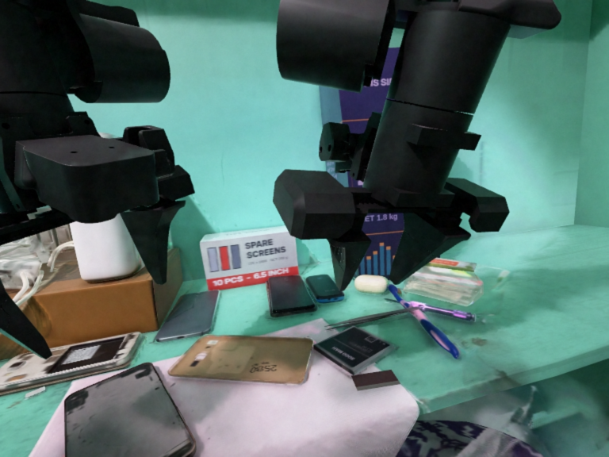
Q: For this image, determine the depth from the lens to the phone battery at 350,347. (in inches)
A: 12.6 inches.
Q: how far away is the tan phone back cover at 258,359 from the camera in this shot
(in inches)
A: 12.7 inches.
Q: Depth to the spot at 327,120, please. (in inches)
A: 23.8 inches.
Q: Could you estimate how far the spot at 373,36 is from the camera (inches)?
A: 6.1 inches.
